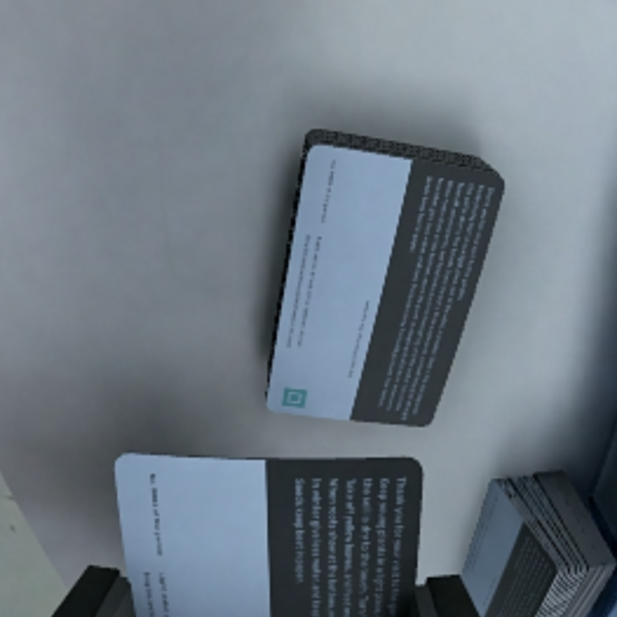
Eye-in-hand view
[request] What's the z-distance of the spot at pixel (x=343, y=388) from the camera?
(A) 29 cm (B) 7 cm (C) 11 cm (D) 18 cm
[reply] (D) 18 cm
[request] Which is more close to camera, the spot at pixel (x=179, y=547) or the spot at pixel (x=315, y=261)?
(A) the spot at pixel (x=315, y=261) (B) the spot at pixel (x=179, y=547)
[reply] (B) the spot at pixel (x=179, y=547)
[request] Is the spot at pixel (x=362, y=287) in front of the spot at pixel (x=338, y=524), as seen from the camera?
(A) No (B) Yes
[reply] (A) No
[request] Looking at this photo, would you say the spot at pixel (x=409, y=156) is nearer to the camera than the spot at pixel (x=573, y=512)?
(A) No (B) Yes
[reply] (B) Yes
